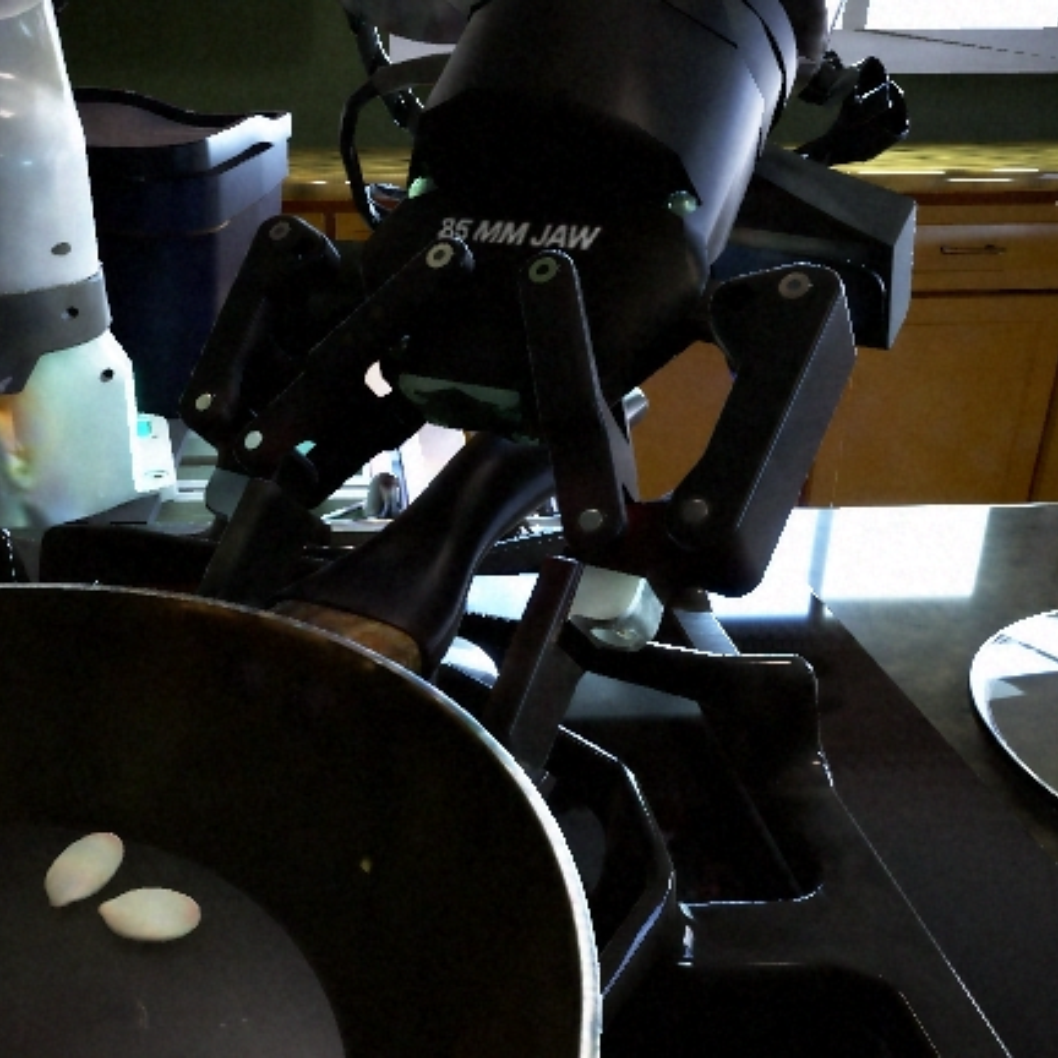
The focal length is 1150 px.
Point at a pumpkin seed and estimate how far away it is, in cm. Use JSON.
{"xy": [167, 917], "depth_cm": 19.7}
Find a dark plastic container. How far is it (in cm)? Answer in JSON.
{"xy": [175, 150], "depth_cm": 78.0}
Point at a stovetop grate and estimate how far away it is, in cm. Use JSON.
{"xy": [755, 704], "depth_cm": 29.4}
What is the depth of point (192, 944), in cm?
19.6
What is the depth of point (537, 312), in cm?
23.2
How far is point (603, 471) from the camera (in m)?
0.216
